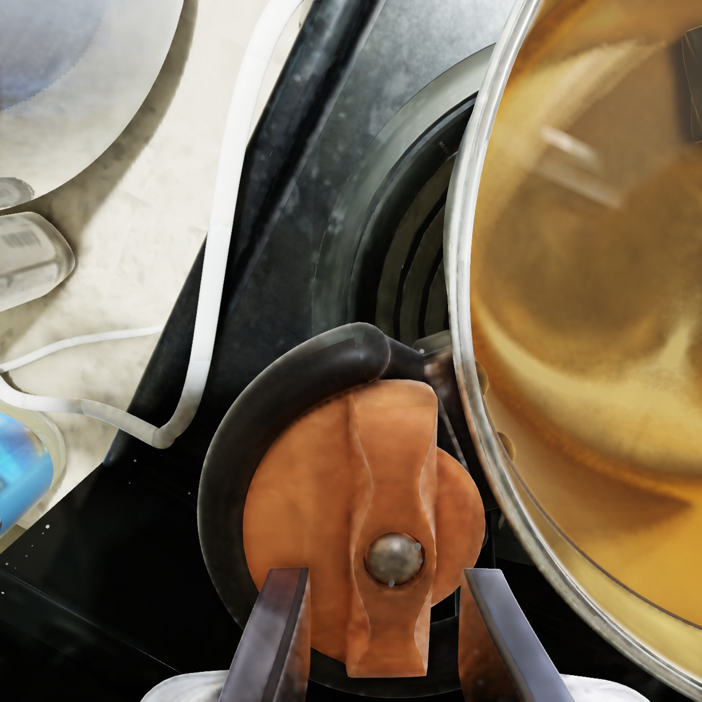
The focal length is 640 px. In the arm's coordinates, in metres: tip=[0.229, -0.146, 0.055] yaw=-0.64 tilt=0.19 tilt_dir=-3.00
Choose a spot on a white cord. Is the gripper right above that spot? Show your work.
White cord: at (201, 356)
Going straight down, the gripper lands at: (388, 583)
Gap right in the image ≈ -0.087 m
Gap up in the image ≈ 0.000 m
Image right, in the arm's axes = (cos(yaw), sin(yaw)) = (cos(-0.64), sin(-0.64)) = (0.802, -0.597)
Image up, in the arm's axes = (-sin(yaw), cos(yaw)) = (0.597, 0.802)
Move = gap right * image right + gap up * image up = -0.087 * (0.802, -0.597) + 0.000 * (0.597, 0.802) = (-0.070, 0.052) m
Goal = tip + move = (0.229, -0.146) + (-0.070, 0.052) = (0.159, -0.094) m
Length of the move = sqrt((-0.070)^2 + 0.052^2) = 0.087 m
Lined up (within 0.02 m)? 0.087 >= 0.02, so no
